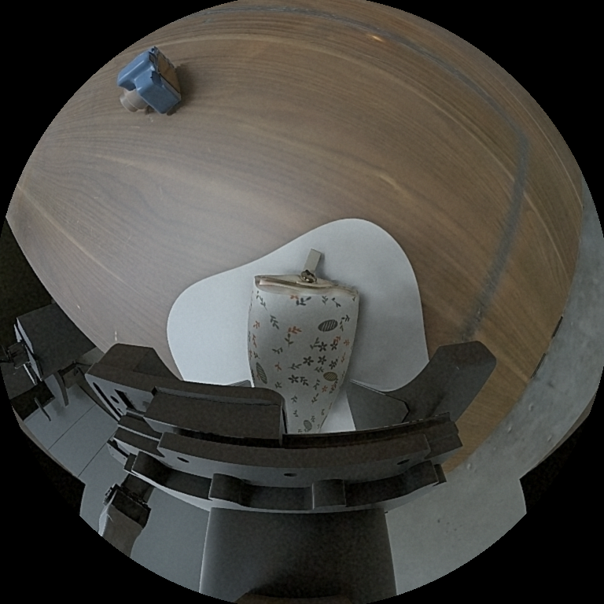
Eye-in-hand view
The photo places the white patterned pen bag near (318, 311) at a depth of 0.115 m.
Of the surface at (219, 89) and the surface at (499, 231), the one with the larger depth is the surface at (499, 231).
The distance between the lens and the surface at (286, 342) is 0.110 m.
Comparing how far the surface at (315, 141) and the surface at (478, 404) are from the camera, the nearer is the surface at (315, 141).
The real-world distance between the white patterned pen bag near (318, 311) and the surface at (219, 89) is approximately 0.208 m.
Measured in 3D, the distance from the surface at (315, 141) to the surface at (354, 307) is 0.122 m.
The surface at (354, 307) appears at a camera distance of 0.132 m.
